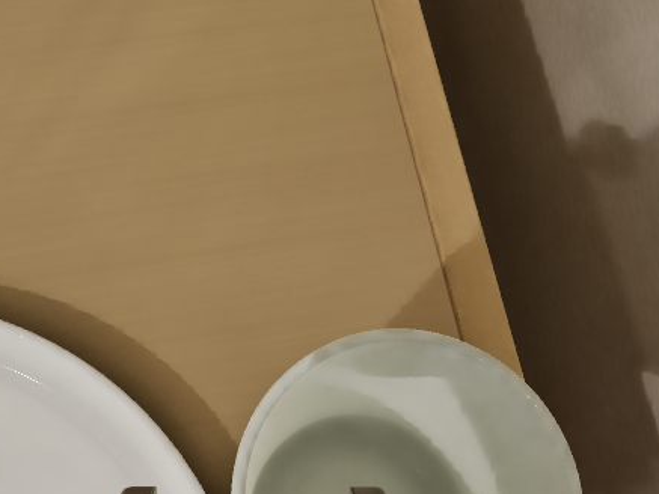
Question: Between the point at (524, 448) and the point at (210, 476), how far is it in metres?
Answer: 0.118

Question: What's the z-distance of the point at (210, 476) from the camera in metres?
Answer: 0.345

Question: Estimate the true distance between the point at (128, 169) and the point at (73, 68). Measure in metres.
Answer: 0.050

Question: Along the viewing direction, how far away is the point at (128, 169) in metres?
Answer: 0.380

